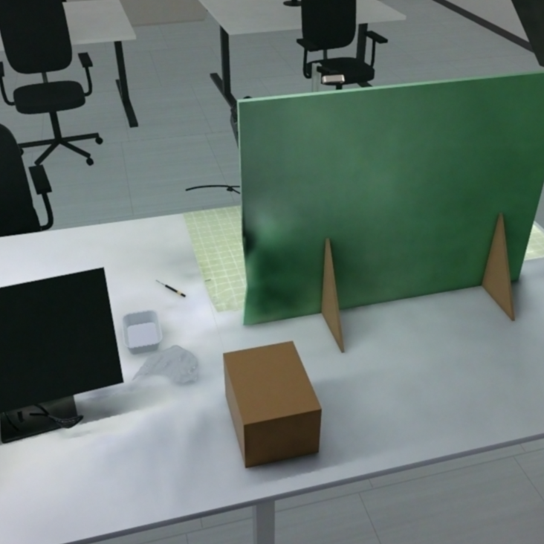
Between the carton located at (285, 401) and the screen board located at (426, 227), the lens is nearest to the carton.
The light gray wrapping located at (182, 361) appears at a camera distance of 1.9 m.
Of the spot at pixel (65, 242) and the light gray food box located at (137, 331), the one in front from the camera's view is the light gray food box located at (137, 331).
The z-distance from the camera to the spot at pixel (463, 270) is 2.2 m.
